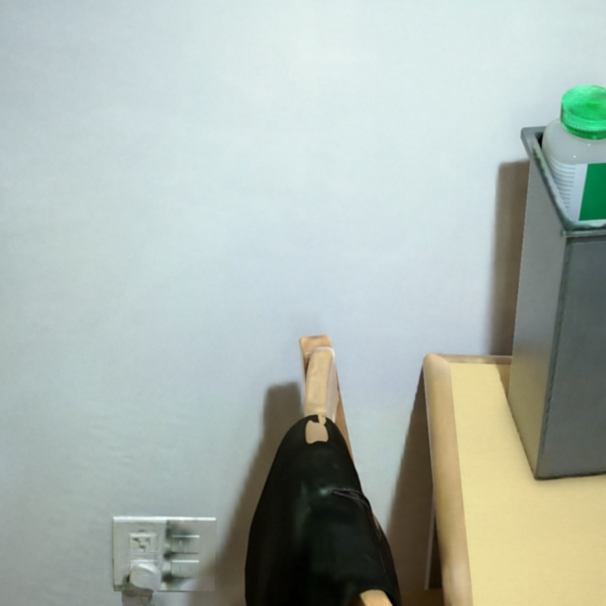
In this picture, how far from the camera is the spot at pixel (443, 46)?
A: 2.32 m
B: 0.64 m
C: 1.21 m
A
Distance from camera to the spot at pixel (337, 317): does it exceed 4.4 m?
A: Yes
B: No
B
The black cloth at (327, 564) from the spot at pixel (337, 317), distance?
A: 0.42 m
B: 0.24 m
A
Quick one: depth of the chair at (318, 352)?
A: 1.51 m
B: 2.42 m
B
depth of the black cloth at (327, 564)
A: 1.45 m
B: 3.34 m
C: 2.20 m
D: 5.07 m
C
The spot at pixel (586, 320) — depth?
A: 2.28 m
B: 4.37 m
A
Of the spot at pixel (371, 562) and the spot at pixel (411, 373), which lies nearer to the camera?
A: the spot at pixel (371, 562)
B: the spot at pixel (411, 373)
A
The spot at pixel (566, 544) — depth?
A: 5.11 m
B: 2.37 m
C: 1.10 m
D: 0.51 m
B
